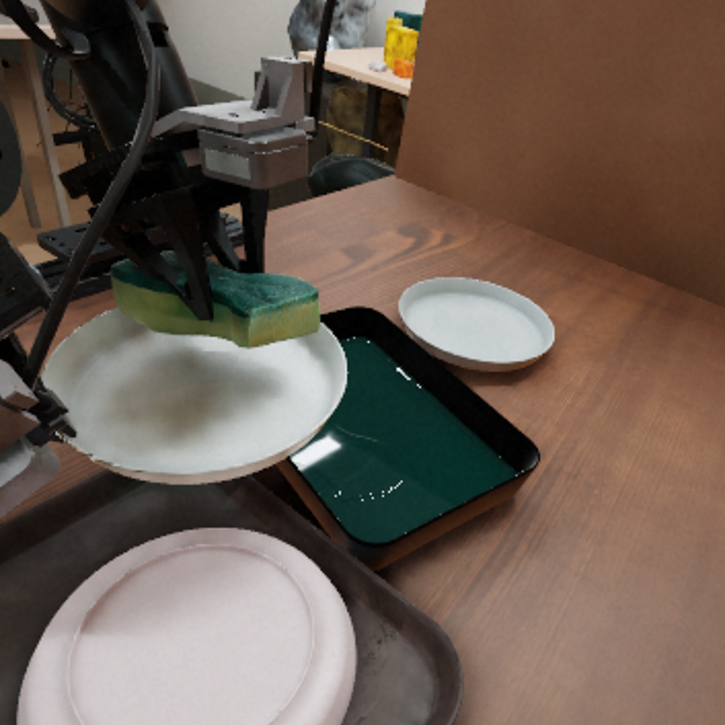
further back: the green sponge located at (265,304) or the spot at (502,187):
the spot at (502,187)
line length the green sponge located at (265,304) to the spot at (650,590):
350 mm
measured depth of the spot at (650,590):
421 mm
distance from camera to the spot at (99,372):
415 mm
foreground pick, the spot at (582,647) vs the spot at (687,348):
the spot at (582,647)
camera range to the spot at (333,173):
1980 mm
